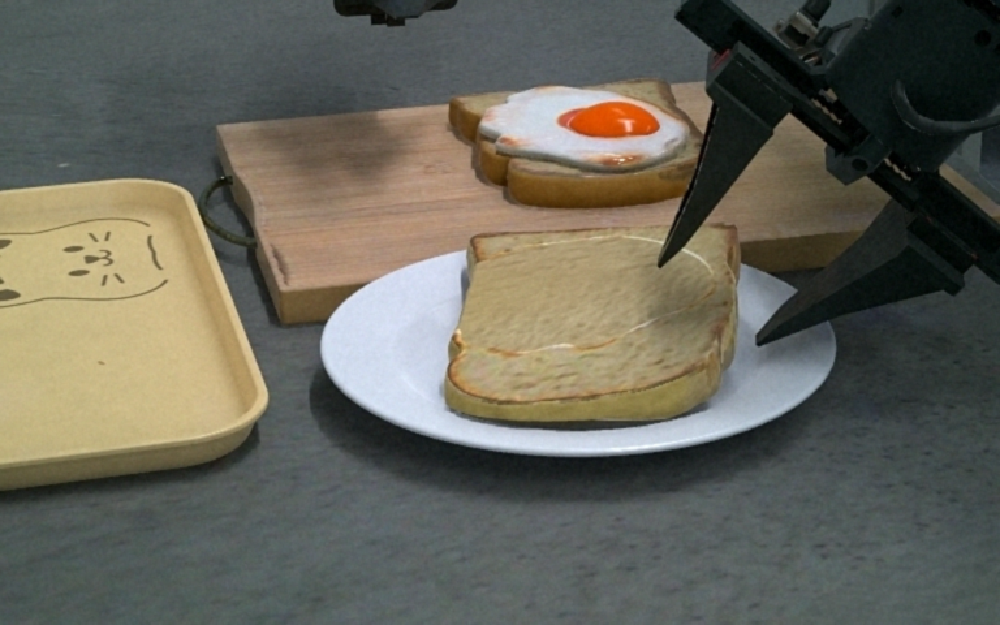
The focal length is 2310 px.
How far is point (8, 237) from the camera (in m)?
1.079
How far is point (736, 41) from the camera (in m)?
0.860
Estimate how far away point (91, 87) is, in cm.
130.4
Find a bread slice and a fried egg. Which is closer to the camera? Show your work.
Bread slice: pixel (514, 330), depth: about 90.0 cm
Fried egg: pixel (636, 142), depth: about 106.9 cm
Comparison: 90.0 < 106.9
Closer: bread slice
